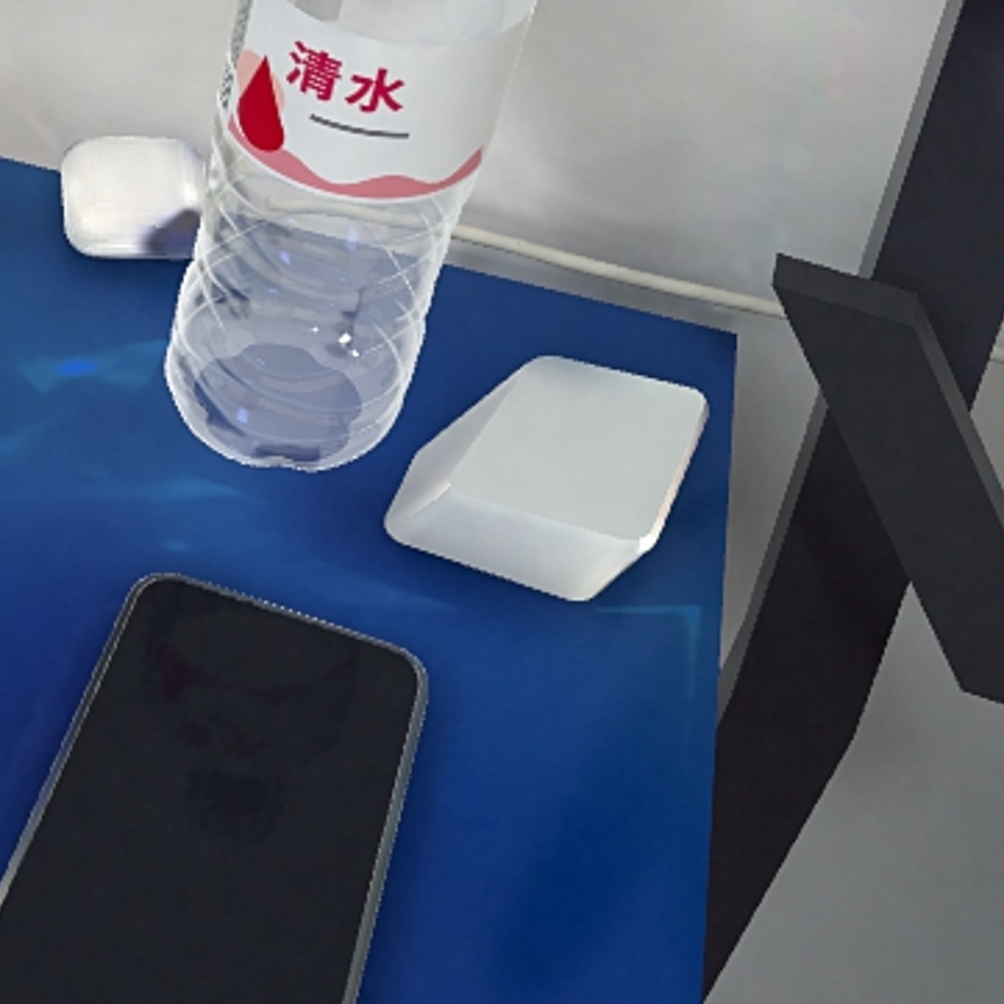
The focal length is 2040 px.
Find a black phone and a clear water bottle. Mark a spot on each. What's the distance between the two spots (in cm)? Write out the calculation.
Black phone: pixel (201, 705), depth ≈ 49.2 cm
Clear water bottle: pixel (307, 120), depth ≈ 47.2 cm
Difference in the image plane ≈ 14.0 cm
Depth difference = 49.2 − 47.2 = 2.0 cm
Total distance = √(difference in the image plane² + depth difference²) = √(14.0² + 2.0²) = 14.1 cm
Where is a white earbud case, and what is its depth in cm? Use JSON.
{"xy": [120, 179], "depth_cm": 61.5}
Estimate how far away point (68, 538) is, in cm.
53.7
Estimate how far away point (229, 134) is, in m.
0.495
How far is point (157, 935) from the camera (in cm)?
44.7
